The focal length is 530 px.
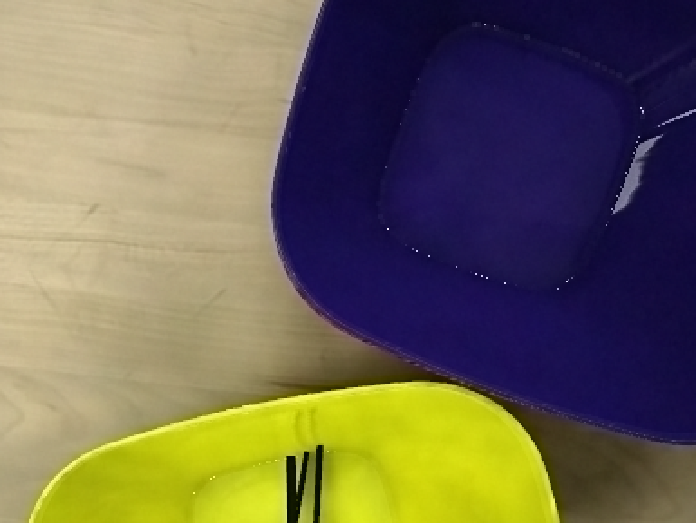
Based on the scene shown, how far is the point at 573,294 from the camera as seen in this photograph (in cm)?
26.5

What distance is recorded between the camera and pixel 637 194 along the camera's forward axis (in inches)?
10.63

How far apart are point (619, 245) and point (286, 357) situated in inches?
6.33

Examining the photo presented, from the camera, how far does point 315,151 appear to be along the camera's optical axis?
0.665ft

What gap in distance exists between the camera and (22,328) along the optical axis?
0.787 feet

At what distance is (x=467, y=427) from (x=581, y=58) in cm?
17.5

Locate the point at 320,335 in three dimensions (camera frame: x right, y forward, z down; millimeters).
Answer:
(-16, 264, 39)

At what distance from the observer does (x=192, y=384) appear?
0.827 ft

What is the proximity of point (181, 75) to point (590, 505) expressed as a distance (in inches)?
11.79

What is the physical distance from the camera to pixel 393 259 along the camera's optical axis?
245mm

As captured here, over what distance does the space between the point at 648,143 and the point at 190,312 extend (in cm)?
22.5

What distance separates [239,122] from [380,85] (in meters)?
0.070

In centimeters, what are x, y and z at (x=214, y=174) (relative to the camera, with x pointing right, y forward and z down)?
(-6.8, 25.9, -4.1)

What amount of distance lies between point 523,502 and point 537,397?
0.154ft

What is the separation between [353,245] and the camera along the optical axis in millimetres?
232

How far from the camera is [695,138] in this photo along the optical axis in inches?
10.34

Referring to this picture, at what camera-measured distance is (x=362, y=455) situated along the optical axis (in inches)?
10.20

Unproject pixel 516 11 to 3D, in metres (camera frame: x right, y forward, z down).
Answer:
(0.068, 0.264, -0.105)
